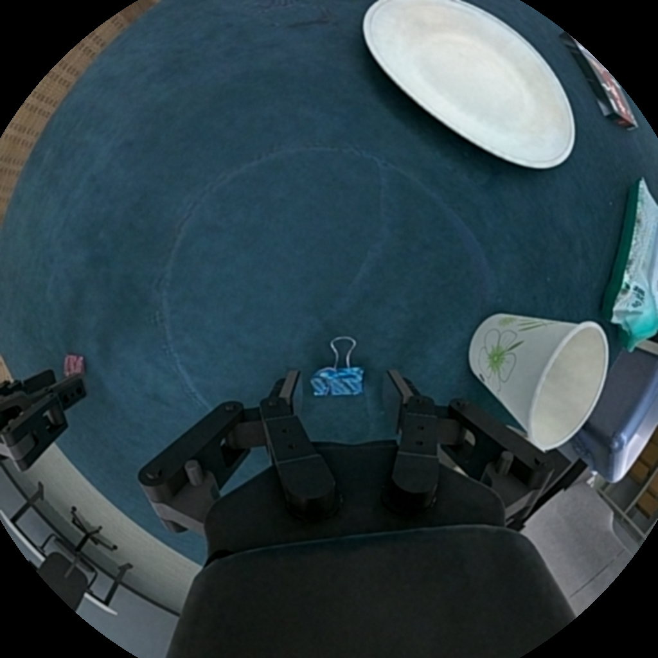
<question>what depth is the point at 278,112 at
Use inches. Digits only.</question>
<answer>5.2</answer>
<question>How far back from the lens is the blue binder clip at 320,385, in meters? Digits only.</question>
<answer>0.164</answer>
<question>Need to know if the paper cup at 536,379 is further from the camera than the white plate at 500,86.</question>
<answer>No.</answer>
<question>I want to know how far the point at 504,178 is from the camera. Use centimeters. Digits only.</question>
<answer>14.2</answer>
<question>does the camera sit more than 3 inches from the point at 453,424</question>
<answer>Yes.</answer>
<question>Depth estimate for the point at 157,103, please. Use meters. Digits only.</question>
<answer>0.121</answer>
